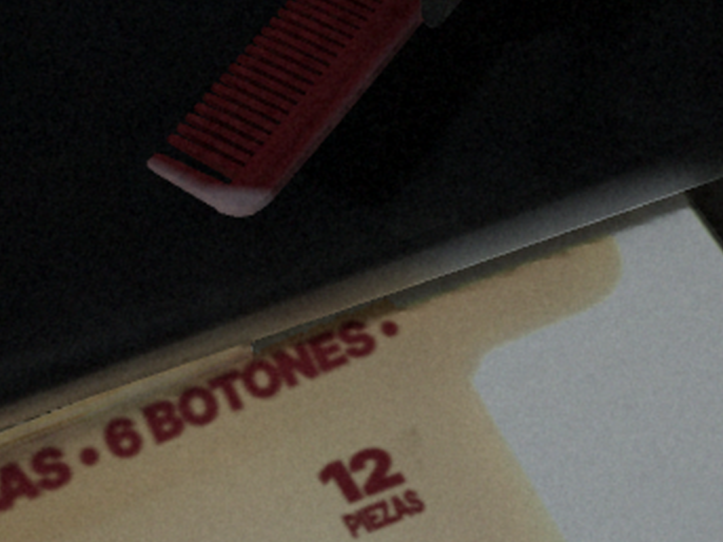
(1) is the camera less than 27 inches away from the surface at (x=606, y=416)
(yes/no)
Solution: yes
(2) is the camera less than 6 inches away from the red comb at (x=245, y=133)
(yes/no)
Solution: no
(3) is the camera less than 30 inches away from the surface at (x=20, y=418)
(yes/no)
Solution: yes
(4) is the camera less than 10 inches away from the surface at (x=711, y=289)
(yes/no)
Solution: no
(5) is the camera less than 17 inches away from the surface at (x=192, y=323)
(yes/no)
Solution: yes
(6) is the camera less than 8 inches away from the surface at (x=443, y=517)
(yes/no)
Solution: no
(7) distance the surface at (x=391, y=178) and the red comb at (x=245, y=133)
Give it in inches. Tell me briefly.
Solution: My estimate is 2.2 inches.
